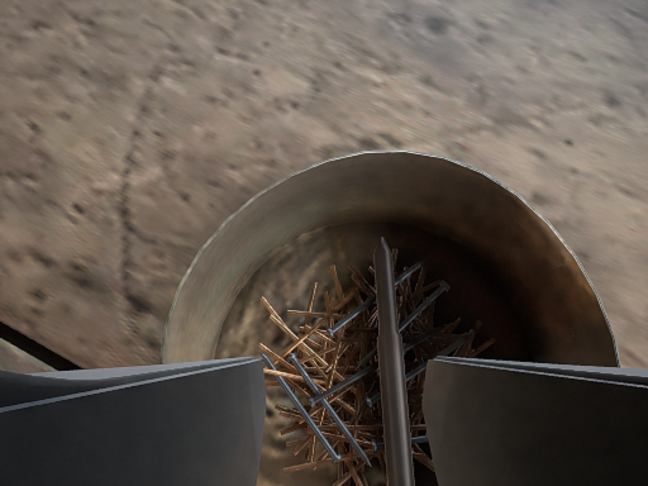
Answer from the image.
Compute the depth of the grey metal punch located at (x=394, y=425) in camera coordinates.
0.150 metres
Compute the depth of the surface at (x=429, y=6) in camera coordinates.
0.219 metres
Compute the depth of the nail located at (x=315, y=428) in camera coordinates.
0.158 metres
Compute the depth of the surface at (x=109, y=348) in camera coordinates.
0.177 metres
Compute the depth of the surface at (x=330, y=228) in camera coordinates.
0.188 metres
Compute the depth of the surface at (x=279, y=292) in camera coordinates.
0.181 metres
